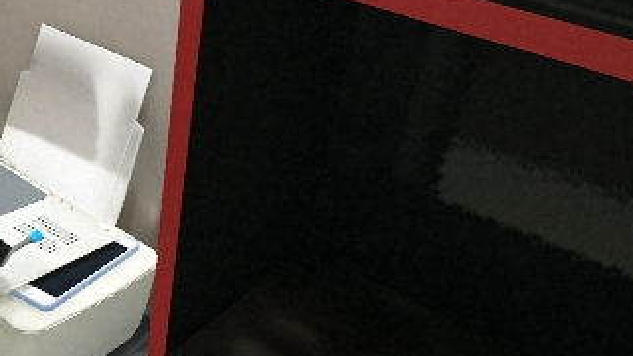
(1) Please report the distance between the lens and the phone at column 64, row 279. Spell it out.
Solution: seventy-one centimetres
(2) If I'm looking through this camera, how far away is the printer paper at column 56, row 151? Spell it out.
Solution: eighty-seven centimetres
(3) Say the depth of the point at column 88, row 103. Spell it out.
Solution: eighty-five centimetres
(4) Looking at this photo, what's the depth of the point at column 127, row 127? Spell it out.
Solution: eighty-two centimetres
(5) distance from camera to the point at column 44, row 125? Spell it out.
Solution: eighty-eight centimetres
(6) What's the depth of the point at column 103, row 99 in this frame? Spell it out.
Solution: eighty-four centimetres
